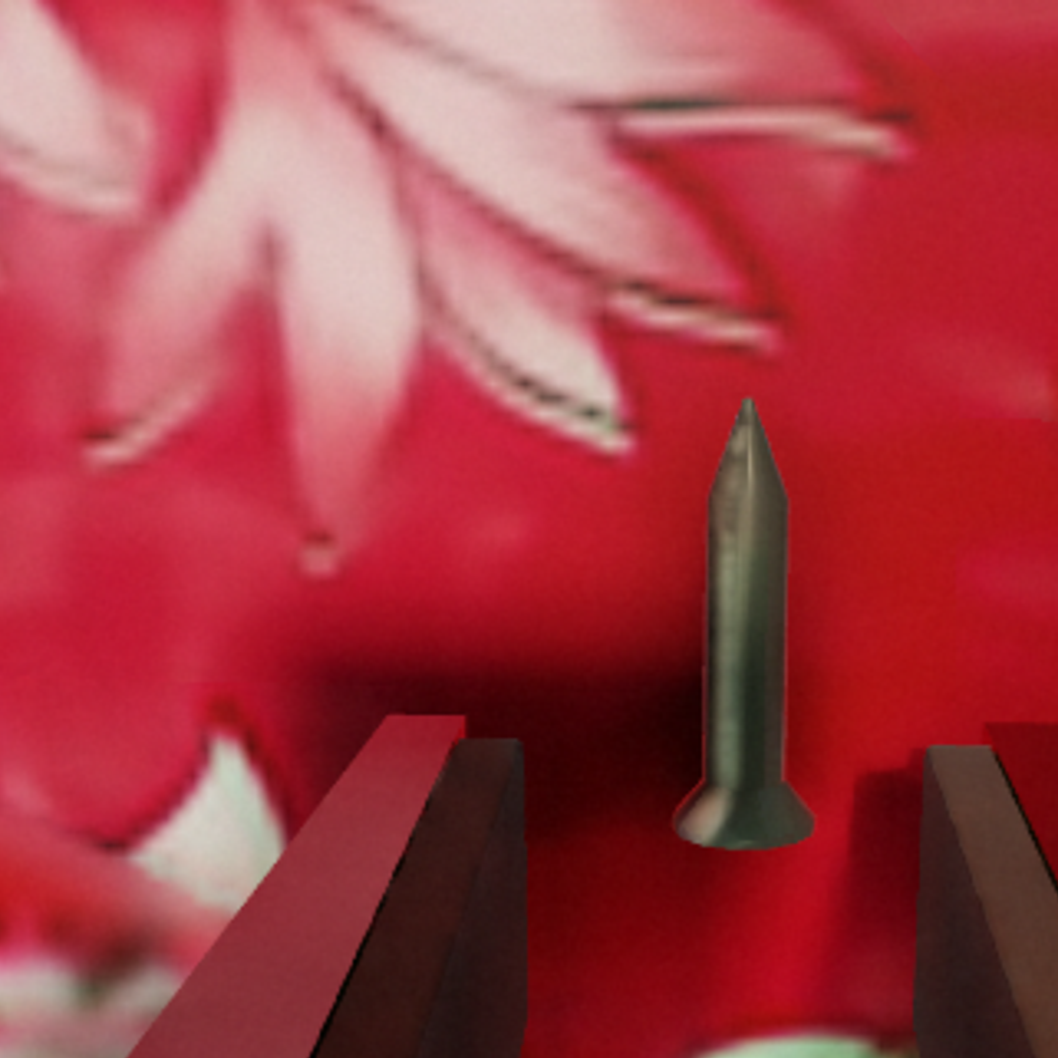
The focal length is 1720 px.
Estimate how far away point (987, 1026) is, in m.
0.062
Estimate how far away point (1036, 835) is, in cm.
6.9
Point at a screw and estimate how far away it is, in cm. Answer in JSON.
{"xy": [753, 492], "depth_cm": 9.2}
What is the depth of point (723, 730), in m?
0.094
